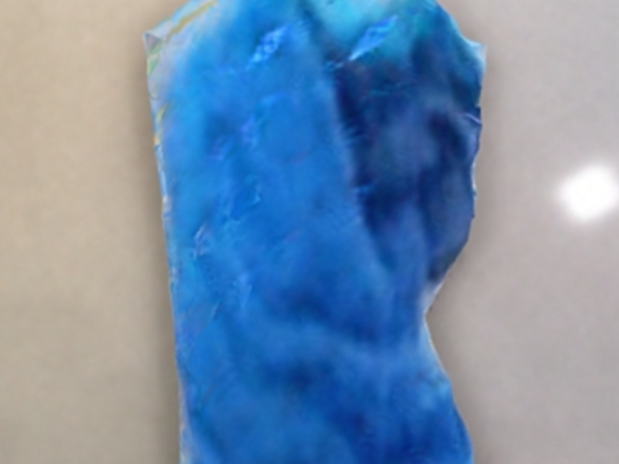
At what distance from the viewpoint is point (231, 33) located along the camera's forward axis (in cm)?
15.4

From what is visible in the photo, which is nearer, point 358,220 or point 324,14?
point 358,220

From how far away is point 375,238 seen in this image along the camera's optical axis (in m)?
0.140

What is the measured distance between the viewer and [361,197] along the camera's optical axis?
0.141 meters

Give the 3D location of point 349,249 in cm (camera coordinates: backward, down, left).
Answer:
(-13.8, 0.4, -0.9)

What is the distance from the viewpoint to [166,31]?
0.156 meters

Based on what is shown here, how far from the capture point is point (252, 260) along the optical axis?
13.5 cm

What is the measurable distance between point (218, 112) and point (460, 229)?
0.221 ft

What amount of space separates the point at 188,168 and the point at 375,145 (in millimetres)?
47

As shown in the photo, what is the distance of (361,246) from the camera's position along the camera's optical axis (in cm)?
13.9

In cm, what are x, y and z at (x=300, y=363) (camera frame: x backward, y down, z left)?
(-13.8, 3.1, 0.2)

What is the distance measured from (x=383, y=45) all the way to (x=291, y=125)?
0.031 meters

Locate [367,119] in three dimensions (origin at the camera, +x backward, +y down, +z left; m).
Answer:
(-0.146, -0.026, -0.014)

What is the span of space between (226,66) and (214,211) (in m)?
0.037

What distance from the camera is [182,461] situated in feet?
0.464

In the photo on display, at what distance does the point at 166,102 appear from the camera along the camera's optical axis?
0.153m

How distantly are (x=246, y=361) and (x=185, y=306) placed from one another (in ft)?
0.084

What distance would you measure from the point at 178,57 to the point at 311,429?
0.095 m

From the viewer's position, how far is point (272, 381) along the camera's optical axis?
134mm
